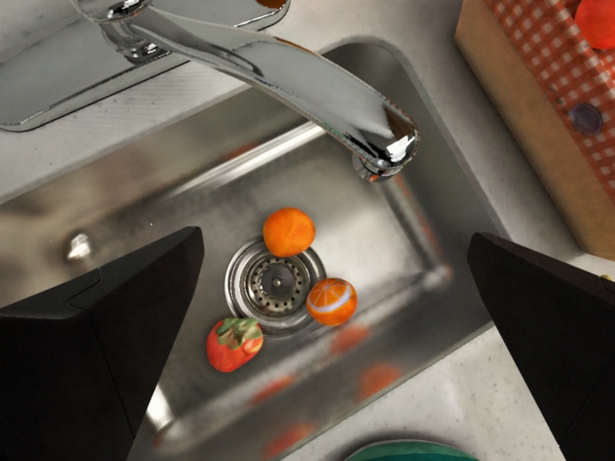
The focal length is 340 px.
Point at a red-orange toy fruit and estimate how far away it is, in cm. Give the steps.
Position in the image: (222, 350)
Endpoints: (206, 344), (261, 344)
Size in pixels = 261 - 206 = 55 px
Actual size: about 6.1 cm
Depth = focal length * actual size / size in pixels = 340 * 6.1 / 55 = 37.7 cm
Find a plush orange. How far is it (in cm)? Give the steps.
Position in the image: (289, 224)
Endpoints: (265, 243), (311, 220)
Size in pixels = sqrt((311 - 265)^2 + (243 - 220)^2) = 51 px
Actual size: about 5.7 cm
Depth = focal length * actual size / size in pixels = 340 * 5.7 / 51 = 38.0 cm
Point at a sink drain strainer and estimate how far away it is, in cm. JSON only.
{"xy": [263, 286], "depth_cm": 43.8}
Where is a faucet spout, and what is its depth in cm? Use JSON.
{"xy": [280, 65], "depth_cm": 13.6}
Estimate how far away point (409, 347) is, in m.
0.320
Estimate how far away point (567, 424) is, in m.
0.075
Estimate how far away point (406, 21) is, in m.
0.294
